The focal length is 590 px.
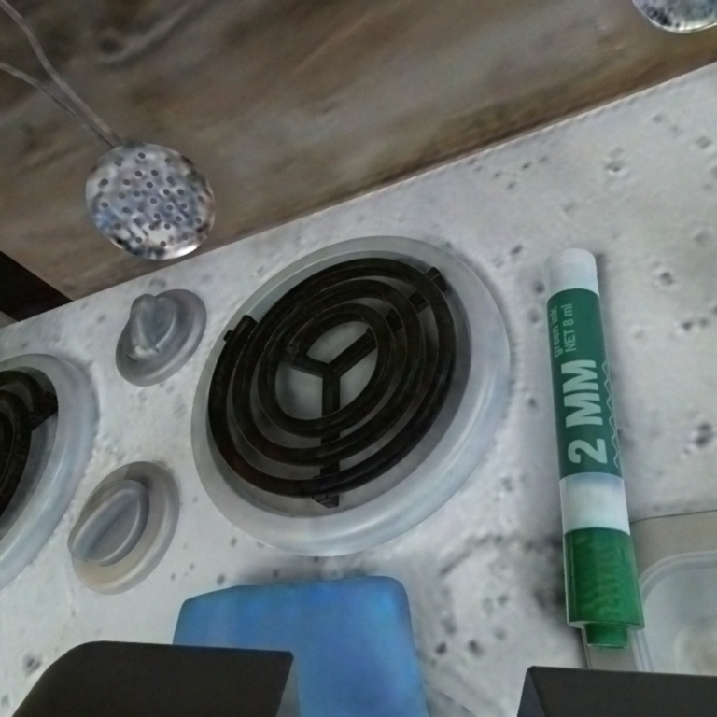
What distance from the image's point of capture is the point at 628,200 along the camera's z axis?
8.56 inches

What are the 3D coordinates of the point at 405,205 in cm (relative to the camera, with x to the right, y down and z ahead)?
(2.1, -6.9, 26.7)

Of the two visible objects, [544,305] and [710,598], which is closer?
[710,598]

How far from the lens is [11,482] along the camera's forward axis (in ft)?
0.888

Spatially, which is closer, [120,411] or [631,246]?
[631,246]

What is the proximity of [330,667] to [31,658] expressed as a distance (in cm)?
15.3

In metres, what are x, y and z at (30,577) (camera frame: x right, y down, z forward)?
(-0.143, 0.096, 0.259)

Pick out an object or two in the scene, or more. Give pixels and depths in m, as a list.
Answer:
- green marker [588, 421]: 0.166 m
- silver slotted ladle [128, 167]: 0.223 m
- stove knob [95, 528]: 0.233 m

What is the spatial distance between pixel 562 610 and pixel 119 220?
208 millimetres

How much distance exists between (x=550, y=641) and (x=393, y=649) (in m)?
0.043

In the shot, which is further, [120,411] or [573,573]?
[120,411]

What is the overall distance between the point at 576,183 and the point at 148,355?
20.2 centimetres

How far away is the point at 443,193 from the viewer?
0.260 meters

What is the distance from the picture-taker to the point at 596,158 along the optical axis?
23.3 centimetres

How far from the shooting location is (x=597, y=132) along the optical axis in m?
0.239

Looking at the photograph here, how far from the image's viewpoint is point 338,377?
0.742 feet

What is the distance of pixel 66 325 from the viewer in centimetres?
34.4

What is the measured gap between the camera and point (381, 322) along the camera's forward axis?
0.216m
